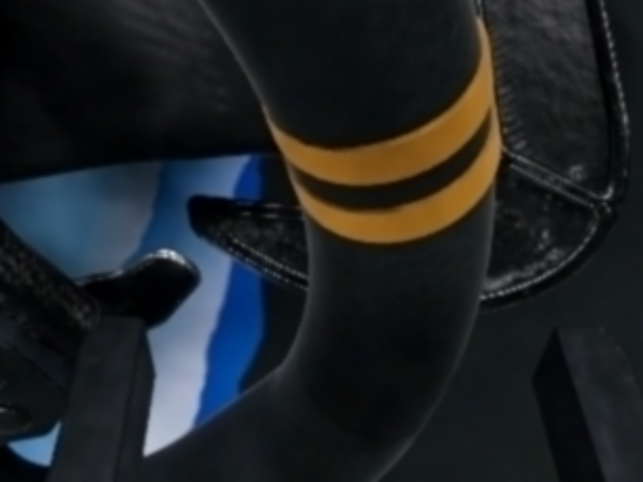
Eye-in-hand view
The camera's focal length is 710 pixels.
What's the camera depth reading for the spot at pixel (326, 460)? Don't use digits. -> Five inches.
Find the distance between the spot at pixel (368, 276) and the camera. Don't use digits. -> Four inches.
Depth reading at the spot at pixel (583, 449)? Don't use digits. -> Four inches.
The spot at pixel (625, 132) is further than the spot at pixel (351, 26) by how much? Don't use digits. -> Six inches.
If I'm looking through this camera, how far away is the spot at pixel (621, 34)? Don't use digits. -> Ten inches.
Estimate, in the real 3D scene, the distance from the spot at pixel (621, 34) to the spot at pixel (351, 26). Don't use digits. -> Eight inches.
Camera distance of the spot at pixel (531, 309)? Don't use digits. -> Ten inches.
